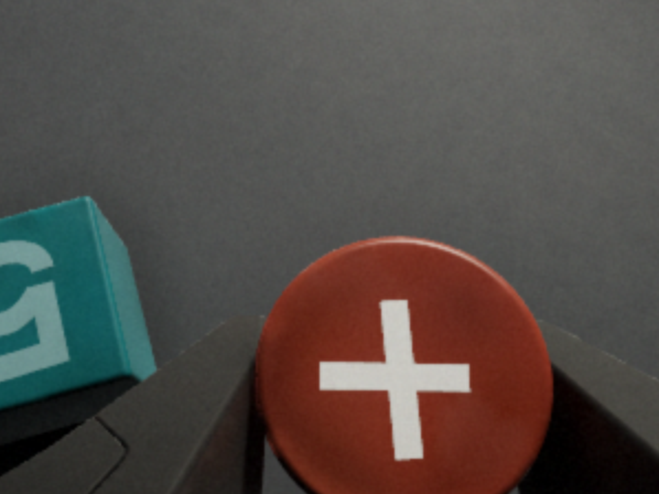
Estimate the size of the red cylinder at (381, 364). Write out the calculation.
True span: about 2.9 cm
Opposite edges: (295, 278), (511, 493)
Apparent span = sqrt((511 - 295)^2 + (493 - 278)^2) = 305 px
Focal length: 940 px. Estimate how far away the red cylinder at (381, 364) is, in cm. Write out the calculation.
Distance = focal length * true span / apparent span = 940 * 2.9 / 305 = 8.9 cm
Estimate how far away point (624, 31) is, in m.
0.180
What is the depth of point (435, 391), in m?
0.089
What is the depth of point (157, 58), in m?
0.181
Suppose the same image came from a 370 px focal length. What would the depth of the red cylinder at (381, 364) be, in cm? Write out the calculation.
Distance = focal length * true span / apparent span = 370 * 2.9 / 305 = 3.5 cm
